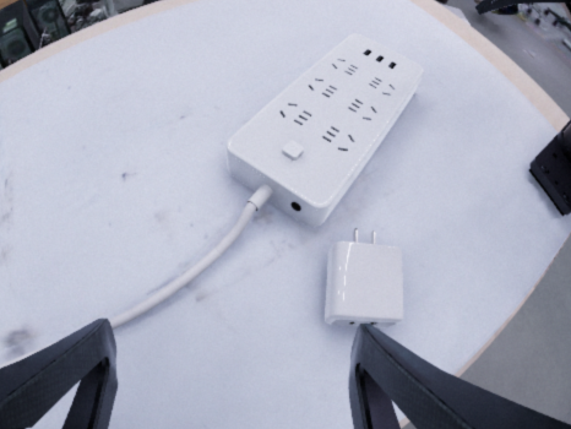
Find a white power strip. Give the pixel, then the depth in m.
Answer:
(332, 131), 0.246 m

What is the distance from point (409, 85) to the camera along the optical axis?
0.29 m

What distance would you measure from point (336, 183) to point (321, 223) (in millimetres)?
32

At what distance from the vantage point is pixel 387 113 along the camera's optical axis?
26.3 centimetres

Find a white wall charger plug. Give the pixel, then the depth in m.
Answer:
(366, 267), 0.200 m

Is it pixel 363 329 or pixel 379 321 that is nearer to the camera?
pixel 363 329

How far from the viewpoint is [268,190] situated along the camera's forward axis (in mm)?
229

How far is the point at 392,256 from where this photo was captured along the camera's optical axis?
205 mm

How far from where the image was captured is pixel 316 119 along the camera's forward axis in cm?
25.1

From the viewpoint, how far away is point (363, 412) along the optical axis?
0.08 metres

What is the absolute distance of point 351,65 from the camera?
0.29 meters

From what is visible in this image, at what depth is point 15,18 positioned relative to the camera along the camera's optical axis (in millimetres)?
923

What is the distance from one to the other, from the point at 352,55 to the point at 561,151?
0.27 meters

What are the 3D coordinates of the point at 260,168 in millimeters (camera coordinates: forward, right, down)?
(224, -17, -31)

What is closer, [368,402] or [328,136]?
[368,402]

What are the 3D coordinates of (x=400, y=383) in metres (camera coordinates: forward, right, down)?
(0.065, 0.026, 0.037)

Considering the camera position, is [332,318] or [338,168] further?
[338,168]

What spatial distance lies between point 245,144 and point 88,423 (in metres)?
0.20

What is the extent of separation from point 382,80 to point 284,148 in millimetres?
132
